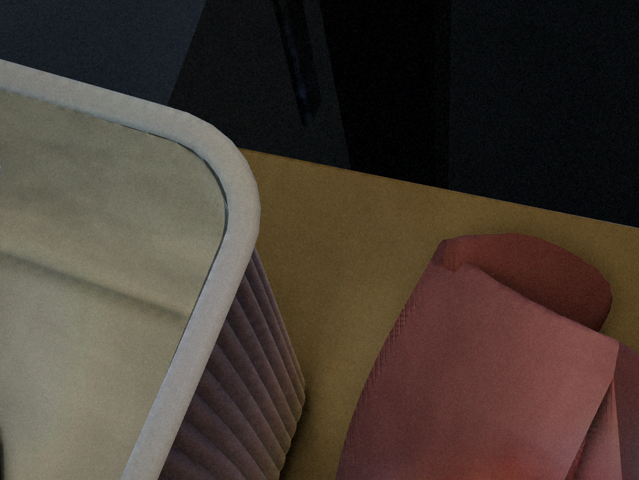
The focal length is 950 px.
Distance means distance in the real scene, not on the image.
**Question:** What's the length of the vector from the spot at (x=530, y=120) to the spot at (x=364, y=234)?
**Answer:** 0.947 m

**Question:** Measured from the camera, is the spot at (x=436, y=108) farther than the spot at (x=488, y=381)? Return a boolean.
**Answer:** True

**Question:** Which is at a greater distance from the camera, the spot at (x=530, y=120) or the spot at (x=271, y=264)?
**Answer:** The spot at (x=530, y=120)

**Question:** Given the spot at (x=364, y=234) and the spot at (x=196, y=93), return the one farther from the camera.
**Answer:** The spot at (x=196, y=93)

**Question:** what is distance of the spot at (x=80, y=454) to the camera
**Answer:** 0.336 m

